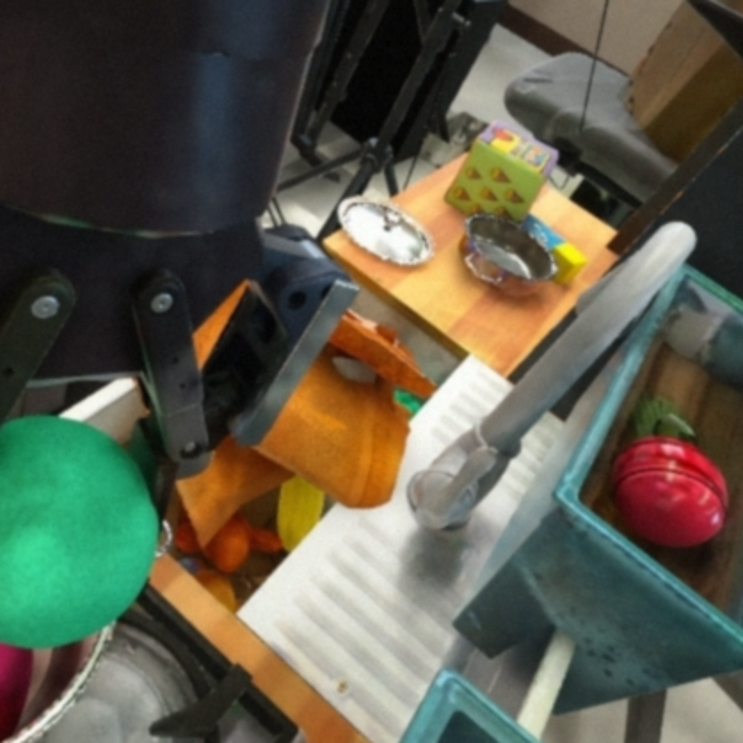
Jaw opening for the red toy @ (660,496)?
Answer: 4.7 centimeters
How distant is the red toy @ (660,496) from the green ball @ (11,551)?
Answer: 27.3 centimeters
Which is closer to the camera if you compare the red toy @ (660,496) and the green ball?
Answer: the green ball
